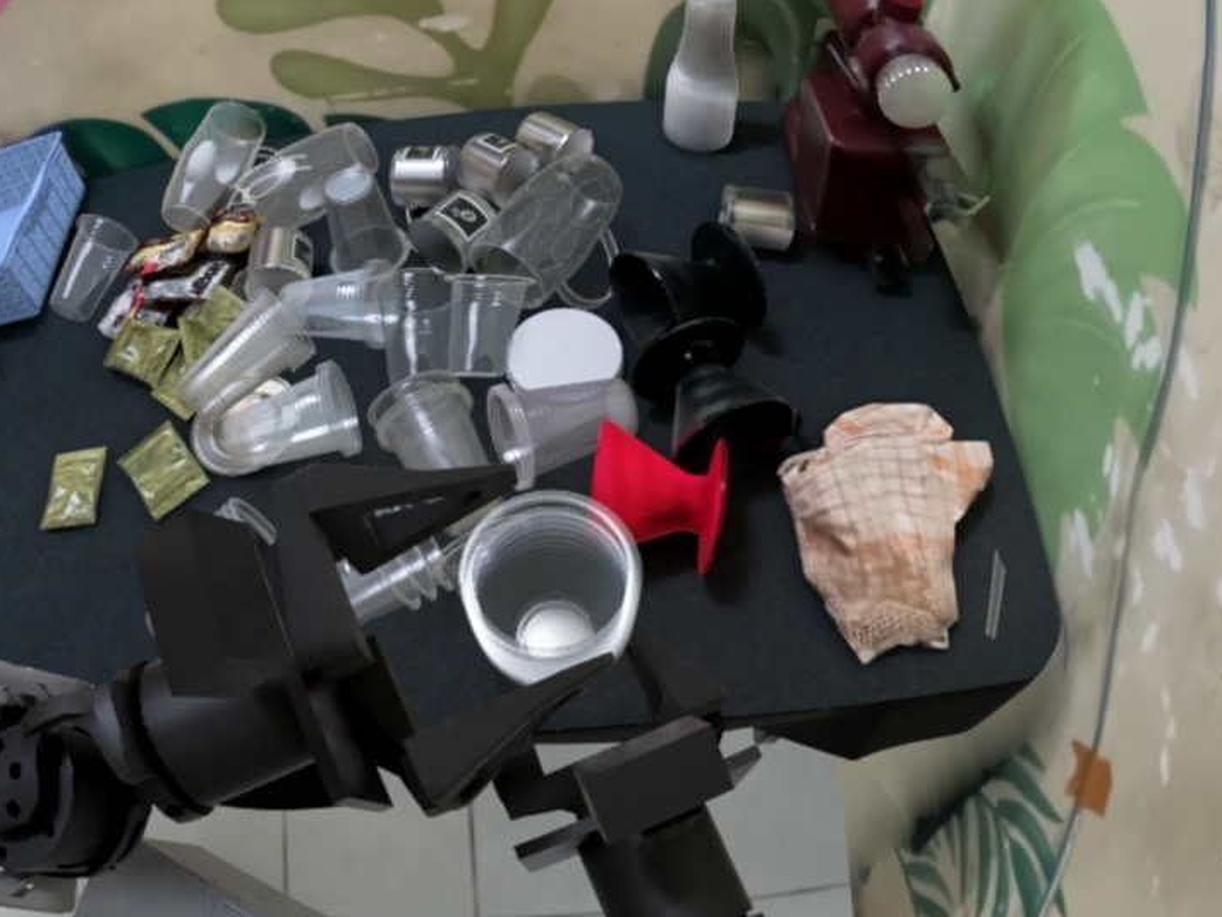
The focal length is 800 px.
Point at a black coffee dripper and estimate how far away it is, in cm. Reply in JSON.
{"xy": [737, 414], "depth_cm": 52.8}
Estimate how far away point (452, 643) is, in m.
0.498
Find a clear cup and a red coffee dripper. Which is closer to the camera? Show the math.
Clear cup: at (416, 301), depth ~ 54.3 cm
Red coffee dripper: at (659, 510), depth ~ 46.3 cm
Comparison: 46.3 < 54.3
Answer: red coffee dripper
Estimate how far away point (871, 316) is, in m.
0.587
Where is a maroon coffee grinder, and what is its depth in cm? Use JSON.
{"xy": [888, 60], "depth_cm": 45.5}
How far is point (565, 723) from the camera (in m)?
0.475
